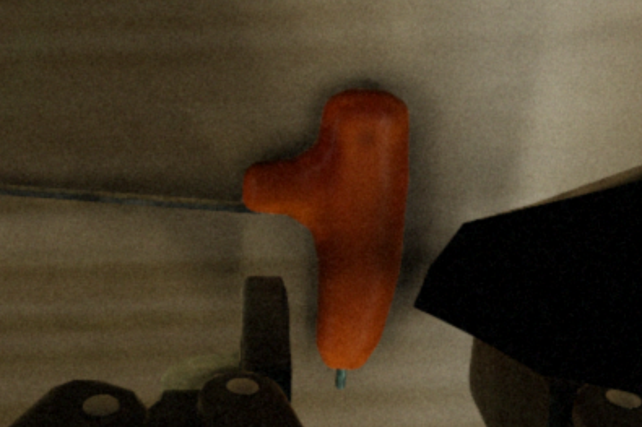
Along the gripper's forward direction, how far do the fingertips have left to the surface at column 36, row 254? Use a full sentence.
The along-axis distance from the fingertips to the surface at column 36, row 254 works out to 1.8 centimetres.

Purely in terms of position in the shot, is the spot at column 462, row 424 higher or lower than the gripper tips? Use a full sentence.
The spot at column 462, row 424 is lower in the shot.

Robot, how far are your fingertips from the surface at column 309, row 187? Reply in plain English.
Straight-line range from the fingertips to the surface at column 309, row 187: 2.9 centimetres.

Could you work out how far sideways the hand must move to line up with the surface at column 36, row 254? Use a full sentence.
Seen from the wrist camera, the surface at column 36, row 254 is offset from the fingertips by 6.7 centimetres to the left.

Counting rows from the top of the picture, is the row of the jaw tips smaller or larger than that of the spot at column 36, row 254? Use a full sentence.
The row number is larger for the jaw tips.

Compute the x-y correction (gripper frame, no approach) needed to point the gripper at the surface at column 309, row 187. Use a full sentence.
To line the gripper up with the surface at column 309, row 187 in its own frame, it should move 1.2 centimetres to the left and 2.5 centimetres up.

